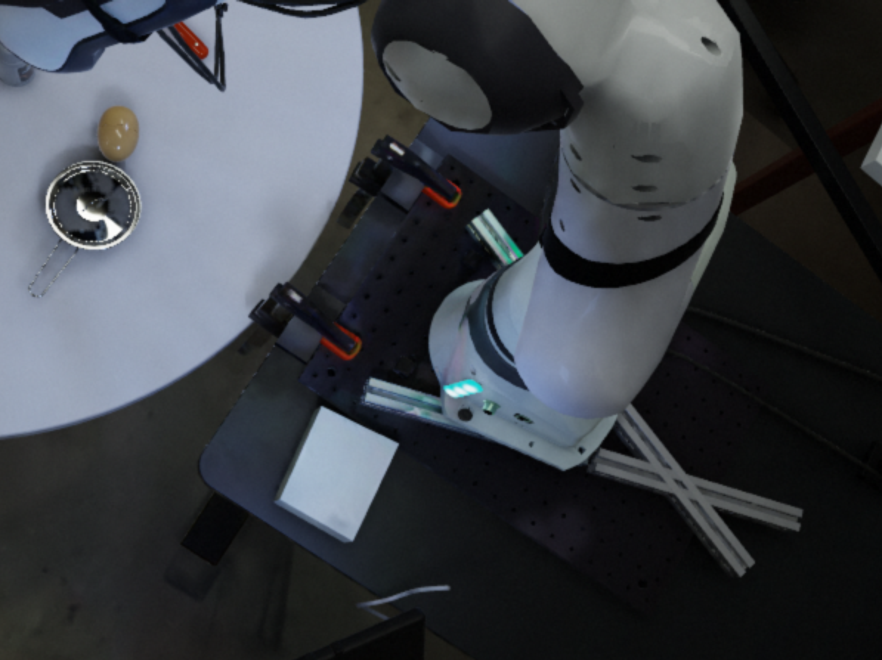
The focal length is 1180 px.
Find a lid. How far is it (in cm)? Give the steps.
Location: (98, 189)
Endpoints: (44, 206), (139, 206)
Size in pixels = 139 − 44 = 95 px
Real size ≈ 10.0 cm
Depth = focal length × real size ÷ size in pixels = 1180 × 10.0 ÷ 95 = 124.2 cm
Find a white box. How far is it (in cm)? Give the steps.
Location: (340, 451)
Endpoints: (310, 524), (358, 424)
Size in pixels = √((358 − 310)² + (524 − 424)²) = 111 px
Real size ≈ 11.0 cm
Depth = focal length × real size ÷ size in pixels = 1180 × 11.0 ÷ 111 = 116.9 cm
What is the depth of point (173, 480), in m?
2.000
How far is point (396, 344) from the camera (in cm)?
124.5
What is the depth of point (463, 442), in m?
1.247
